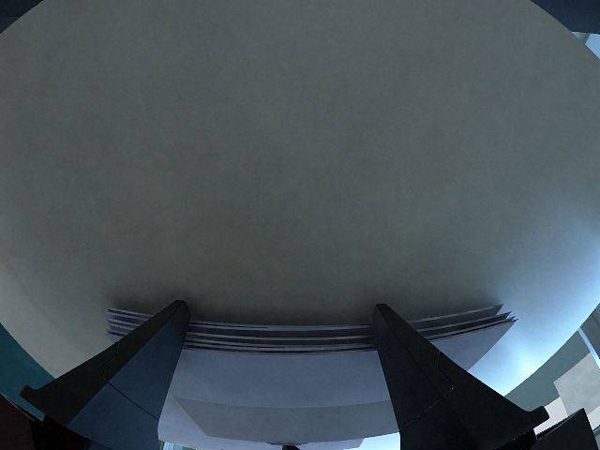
| nearer of point (284, 370) and point (240, 412) | point (284, 370) |
| point (155, 388) camera depth (centimetres) | 7.1 |
| camera-to-point (250, 339) distance (centimetres) | 10.1 |
| point (368, 342) depth estimate (centimetres) | 10.2 |
